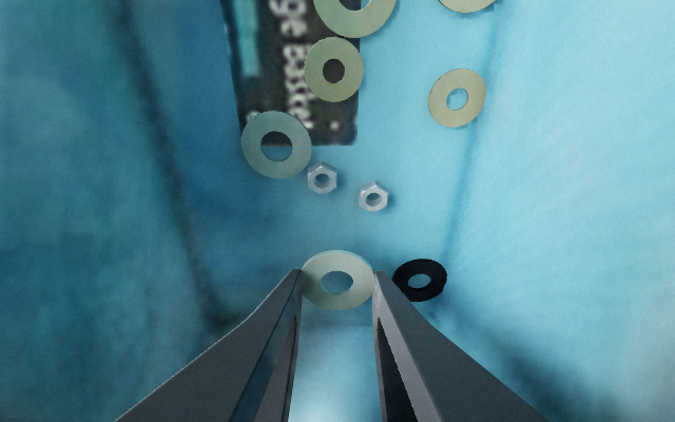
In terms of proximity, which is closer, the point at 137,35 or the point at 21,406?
the point at 21,406

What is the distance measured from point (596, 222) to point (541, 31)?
0.05m

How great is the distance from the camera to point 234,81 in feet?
0.31

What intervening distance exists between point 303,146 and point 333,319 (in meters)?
0.09

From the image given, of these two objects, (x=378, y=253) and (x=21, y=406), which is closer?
(x=21, y=406)

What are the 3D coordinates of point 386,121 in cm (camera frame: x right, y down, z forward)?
(1.6, -2.9, 10.1)

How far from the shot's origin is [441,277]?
0.14 metres

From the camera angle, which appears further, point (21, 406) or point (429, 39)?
point (429, 39)

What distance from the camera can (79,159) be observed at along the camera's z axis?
0.07 metres

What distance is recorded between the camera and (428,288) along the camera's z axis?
0.14 meters

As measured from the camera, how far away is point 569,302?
0.220 ft

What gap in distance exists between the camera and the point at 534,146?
7.7 cm

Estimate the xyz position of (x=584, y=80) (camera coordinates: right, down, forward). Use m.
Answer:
(0.048, -0.026, 0.061)

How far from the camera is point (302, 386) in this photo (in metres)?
0.13

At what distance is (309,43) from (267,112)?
0.078 ft

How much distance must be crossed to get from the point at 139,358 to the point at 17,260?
5.5 centimetres

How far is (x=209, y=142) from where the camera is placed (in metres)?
0.10
